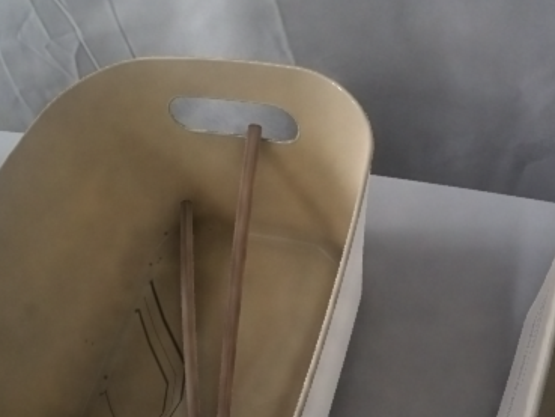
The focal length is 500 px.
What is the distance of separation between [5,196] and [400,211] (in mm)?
253

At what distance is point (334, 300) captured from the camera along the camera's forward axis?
0.516 feet

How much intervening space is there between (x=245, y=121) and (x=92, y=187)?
202 mm

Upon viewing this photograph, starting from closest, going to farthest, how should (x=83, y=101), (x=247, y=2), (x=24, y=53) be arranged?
(x=83, y=101), (x=247, y=2), (x=24, y=53)

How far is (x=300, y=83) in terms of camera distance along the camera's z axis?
9.13 inches

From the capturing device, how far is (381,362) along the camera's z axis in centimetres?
28.6

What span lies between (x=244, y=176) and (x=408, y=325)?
0.136m

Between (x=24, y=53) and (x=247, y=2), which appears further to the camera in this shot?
(x=24, y=53)

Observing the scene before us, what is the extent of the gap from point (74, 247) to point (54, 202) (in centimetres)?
3.3

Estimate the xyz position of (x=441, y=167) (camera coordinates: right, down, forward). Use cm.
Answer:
(15.3, -3.8, 45.0)

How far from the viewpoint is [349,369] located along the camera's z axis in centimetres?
28.7

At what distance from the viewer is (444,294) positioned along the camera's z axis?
11.92 inches

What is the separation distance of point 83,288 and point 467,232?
0.834 feet

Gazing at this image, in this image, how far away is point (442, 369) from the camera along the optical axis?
0.275 metres

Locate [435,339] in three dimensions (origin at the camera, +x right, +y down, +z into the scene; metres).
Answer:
(0.096, 0.080, 0.287)

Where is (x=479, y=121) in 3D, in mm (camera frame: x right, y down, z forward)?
(165, -73, 385)

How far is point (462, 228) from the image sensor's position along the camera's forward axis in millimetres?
327

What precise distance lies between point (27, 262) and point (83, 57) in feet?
0.953

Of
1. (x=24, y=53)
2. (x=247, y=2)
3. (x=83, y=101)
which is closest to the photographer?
(x=83, y=101)

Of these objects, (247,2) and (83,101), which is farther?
(247,2)

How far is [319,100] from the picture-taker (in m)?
0.232

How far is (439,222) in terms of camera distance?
333mm
